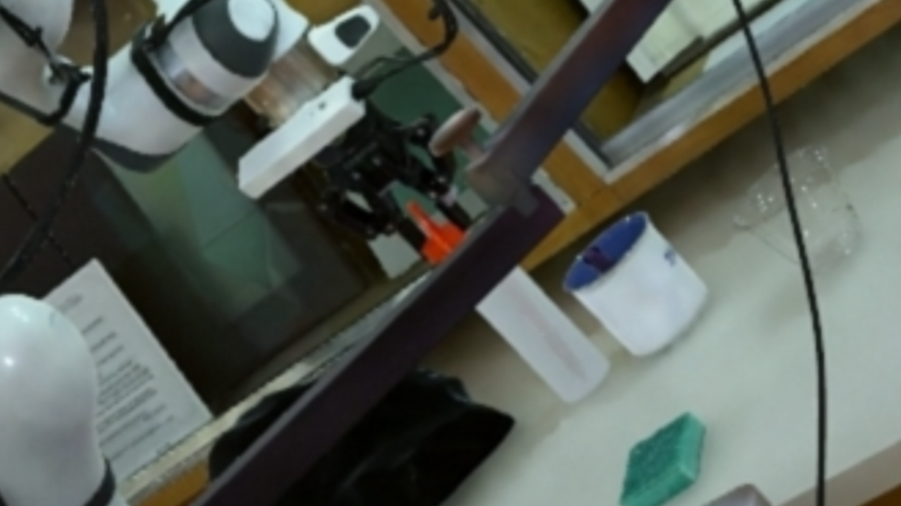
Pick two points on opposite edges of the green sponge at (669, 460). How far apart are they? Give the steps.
Real size ≈ 7.7 cm
Edge pixels: (621, 493), (702, 438)
Size in pixels = sqrt((702 - 621)^2 + (493 - 438)^2) = 98 px
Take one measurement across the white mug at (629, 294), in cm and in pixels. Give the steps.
Real size ≈ 8.8 cm
Edge pixels: (601, 322), (674, 250)
Size in pixels = sqrt((674 - 601)^2 + (322 - 250)^2) = 103 px
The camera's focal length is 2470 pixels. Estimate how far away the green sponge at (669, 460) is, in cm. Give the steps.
Depth = focal length * real size / size in pixels = 2470 * 7.7 / 98 = 194.1 cm
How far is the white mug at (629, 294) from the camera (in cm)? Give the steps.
Depth = focal length * real size / size in pixels = 2470 * 8.8 / 103 = 211.0 cm
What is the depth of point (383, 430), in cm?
227.1
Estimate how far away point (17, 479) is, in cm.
147.4
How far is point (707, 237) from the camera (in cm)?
226.5
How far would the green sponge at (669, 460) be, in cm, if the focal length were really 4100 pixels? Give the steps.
Depth = focal length * real size / size in pixels = 4100 * 7.7 / 98 = 322.1 cm
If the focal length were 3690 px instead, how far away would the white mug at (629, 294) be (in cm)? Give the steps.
Depth = focal length * real size / size in pixels = 3690 * 8.8 / 103 = 315.3 cm
